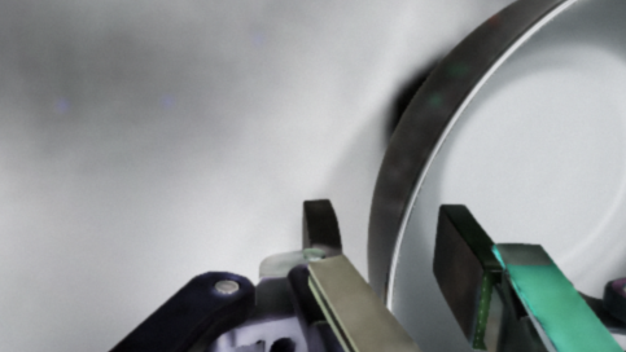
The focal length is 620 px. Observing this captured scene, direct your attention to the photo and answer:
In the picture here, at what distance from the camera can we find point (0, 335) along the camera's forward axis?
0.20m

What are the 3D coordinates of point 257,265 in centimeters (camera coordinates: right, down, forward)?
(-2.0, 3.2, 22.0)

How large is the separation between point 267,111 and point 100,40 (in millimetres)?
57

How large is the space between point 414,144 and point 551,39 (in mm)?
91

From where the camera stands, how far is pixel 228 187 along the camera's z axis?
20.8 cm

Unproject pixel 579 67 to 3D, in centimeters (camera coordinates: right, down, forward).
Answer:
(9.6, -3.9, 22.9)

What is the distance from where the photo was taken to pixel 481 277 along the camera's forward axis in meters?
0.14

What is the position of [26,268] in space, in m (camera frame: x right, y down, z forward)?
(-0.092, 0.030, 0.195)

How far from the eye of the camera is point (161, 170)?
199 mm

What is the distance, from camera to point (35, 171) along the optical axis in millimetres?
187

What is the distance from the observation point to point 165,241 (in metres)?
0.21

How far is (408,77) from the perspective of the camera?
0.706 feet

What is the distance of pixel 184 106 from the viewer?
0.20m

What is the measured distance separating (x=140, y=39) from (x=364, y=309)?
122 mm

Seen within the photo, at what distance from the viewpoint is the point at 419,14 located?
0.21m
